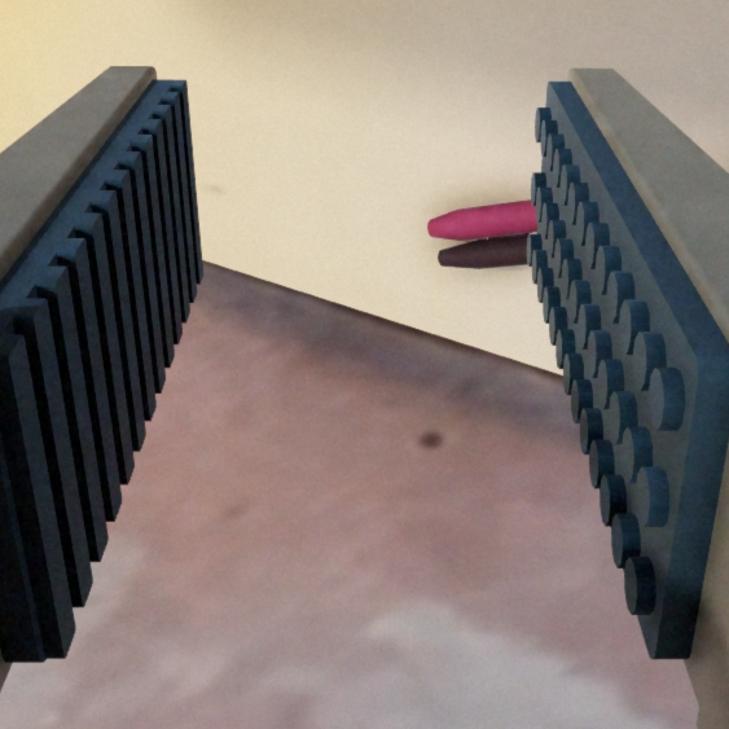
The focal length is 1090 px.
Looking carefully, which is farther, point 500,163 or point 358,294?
point 358,294

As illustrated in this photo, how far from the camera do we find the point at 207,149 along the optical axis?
0.343 meters

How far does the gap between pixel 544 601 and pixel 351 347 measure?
0.385 feet

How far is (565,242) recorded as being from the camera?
0.085m

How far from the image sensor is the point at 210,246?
36.3 centimetres

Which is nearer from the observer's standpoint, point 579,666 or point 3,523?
point 3,523

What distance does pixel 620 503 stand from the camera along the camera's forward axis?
0.066 metres

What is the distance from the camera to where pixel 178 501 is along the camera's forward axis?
281mm

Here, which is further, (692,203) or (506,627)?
(506,627)

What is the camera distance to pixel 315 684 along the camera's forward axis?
232 mm

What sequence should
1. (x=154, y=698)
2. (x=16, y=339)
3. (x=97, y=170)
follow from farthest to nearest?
1. (x=154, y=698)
2. (x=97, y=170)
3. (x=16, y=339)

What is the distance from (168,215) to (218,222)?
270mm

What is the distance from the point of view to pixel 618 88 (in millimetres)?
92

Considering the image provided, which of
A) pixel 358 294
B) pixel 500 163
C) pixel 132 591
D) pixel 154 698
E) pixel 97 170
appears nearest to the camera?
pixel 97 170

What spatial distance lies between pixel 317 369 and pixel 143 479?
0.068 m

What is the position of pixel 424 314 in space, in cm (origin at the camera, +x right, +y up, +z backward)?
(1.8, 1.5, -32.9)

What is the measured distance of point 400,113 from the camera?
29.9cm

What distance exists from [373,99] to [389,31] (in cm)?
2.0

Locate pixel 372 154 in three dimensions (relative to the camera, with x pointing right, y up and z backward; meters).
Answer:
(0.002, 0.060, -0.311)

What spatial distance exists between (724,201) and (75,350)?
0.040 meters

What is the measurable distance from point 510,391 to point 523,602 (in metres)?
0.086

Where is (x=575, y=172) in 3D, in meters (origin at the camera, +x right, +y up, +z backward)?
(0.016, 0.014, -0.082)

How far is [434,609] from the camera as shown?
25.1 cm
